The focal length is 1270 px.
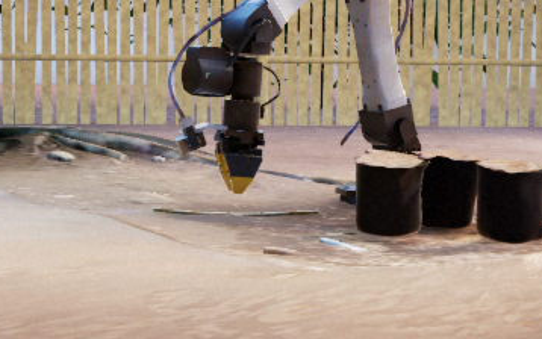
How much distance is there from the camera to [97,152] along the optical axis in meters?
2.392

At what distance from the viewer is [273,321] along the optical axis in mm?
1090

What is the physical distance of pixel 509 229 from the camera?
1.677 m

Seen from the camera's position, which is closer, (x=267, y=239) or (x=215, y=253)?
(x=215, y=253)

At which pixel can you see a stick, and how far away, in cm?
[90,147], 239.8 cm

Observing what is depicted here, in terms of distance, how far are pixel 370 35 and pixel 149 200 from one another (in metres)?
0.454

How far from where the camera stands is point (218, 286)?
1.240 m

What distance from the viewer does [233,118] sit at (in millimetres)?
1954

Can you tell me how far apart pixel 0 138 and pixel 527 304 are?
1.524 m

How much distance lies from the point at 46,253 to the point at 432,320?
50.0cm

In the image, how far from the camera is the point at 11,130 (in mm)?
2524

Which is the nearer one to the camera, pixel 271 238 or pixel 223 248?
pixel 223 248

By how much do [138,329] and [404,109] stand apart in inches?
45.38

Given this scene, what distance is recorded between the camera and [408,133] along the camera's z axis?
6.947 ft

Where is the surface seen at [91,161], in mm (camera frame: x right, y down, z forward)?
(-332, -15, 2338)

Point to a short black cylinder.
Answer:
(498, 195)

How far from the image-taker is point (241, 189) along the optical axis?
77.36 inches

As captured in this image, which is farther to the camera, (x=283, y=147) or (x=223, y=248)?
(x=283, y=147)

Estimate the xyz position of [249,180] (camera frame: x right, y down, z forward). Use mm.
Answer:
(-34, 17, 1950)
